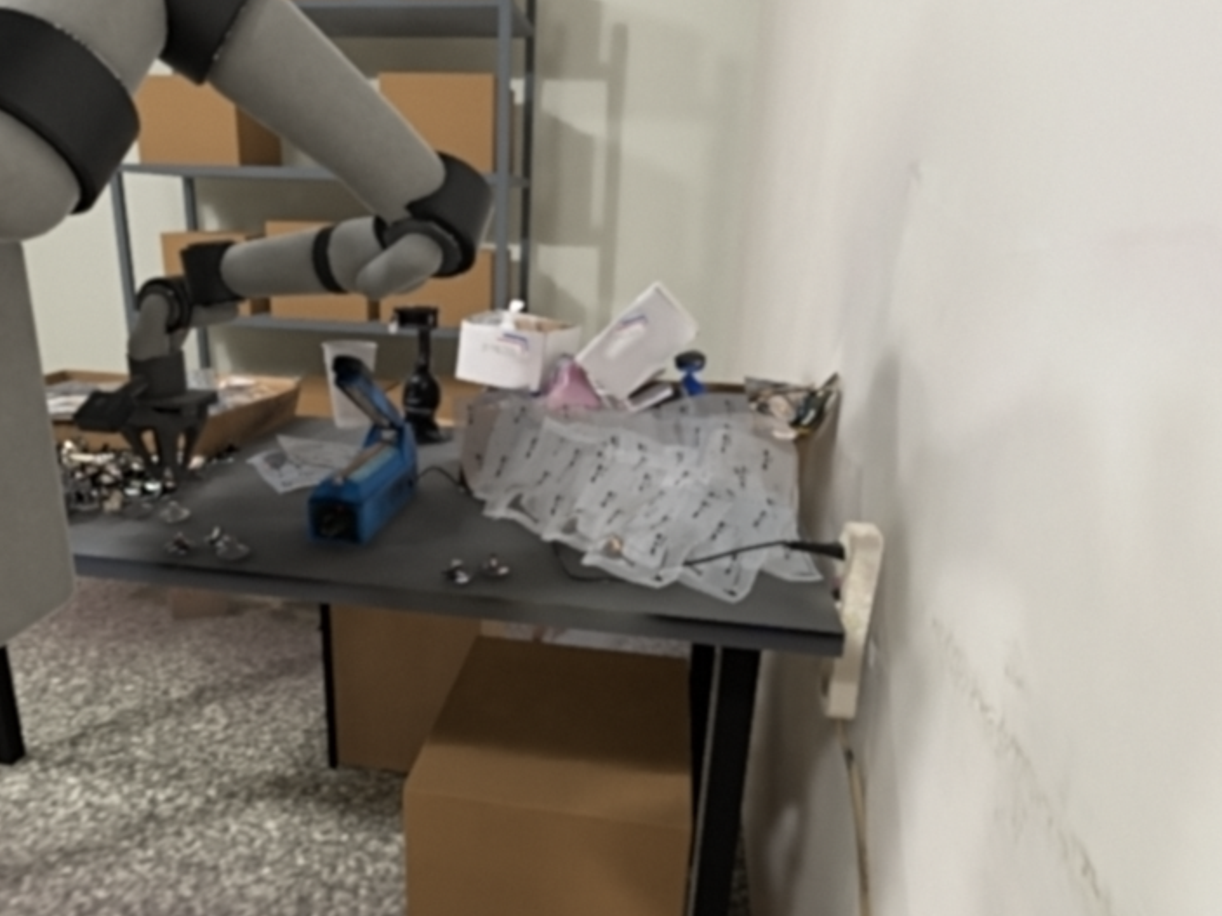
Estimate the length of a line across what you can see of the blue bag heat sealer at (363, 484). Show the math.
True span ~ 17.9 cm
Opposite edges: (354, 543), (380, 390)
Span in the image = sqrt((380 - 354)**2 + (543 - 390)**2) = 155 px
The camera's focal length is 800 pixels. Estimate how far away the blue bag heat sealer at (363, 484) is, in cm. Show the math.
Distance from the camera = focal length * true span / span in the image = 800 * 17.9 / 155 = 92.4 cm
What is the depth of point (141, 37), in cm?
48.1
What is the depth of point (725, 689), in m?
0.82
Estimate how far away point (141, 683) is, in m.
1.92
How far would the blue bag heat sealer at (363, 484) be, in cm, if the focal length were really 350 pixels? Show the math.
Distance from the camera = focal length * true span / span in the image = 350 * 17.9 / 155 = 40.4 cm
